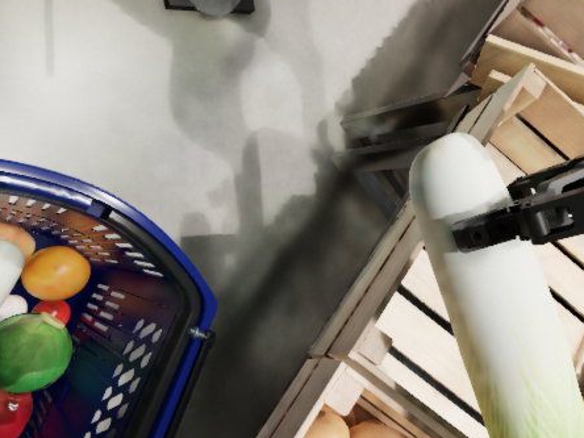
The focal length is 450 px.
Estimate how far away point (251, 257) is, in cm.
91.9
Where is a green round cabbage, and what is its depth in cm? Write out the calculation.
Pixel: (41, 341)
Edge pixels: (21, 313), (28, 391)
Apparent span = sqrt((28 - 21)^2 + (391 - 313)^2) = 78 px
True span: about 10.1 cm
Depth = focal length * true span / apparent span = 450 * 10.1 / 78 = 58.3 cm
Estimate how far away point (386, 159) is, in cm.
90.8
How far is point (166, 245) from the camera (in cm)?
44.6
